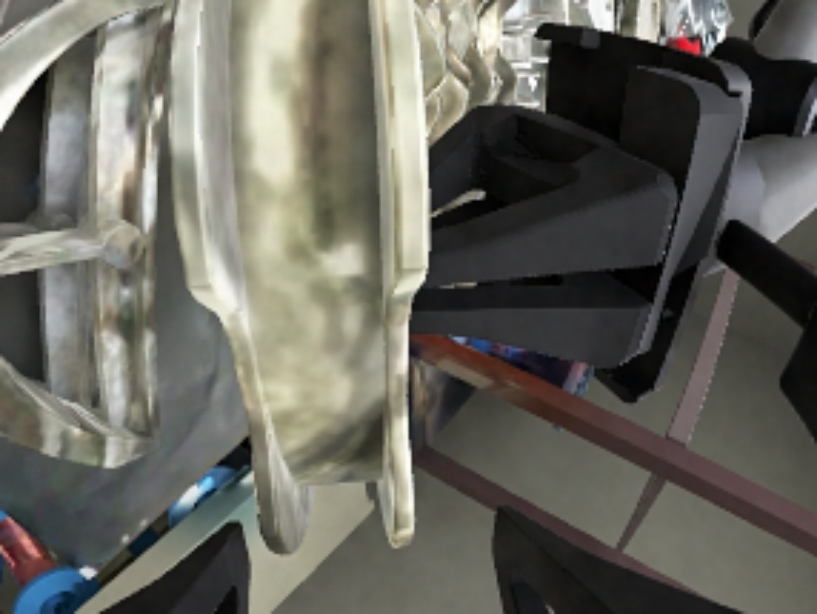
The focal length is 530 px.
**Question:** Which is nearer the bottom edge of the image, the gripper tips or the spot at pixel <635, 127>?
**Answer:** the gripper tips

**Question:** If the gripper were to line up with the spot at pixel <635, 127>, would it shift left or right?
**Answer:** right

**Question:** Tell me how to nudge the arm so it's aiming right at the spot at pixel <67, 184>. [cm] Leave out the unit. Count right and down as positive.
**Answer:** (-11.2, -7.6)

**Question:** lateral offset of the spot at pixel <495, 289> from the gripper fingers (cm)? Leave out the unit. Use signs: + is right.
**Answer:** 2.8

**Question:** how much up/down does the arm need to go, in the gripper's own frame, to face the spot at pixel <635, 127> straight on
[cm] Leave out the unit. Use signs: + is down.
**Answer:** -9.0

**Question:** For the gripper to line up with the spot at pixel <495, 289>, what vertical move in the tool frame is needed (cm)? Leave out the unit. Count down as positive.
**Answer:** -5.1

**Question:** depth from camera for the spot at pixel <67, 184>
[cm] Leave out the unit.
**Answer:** 17.5

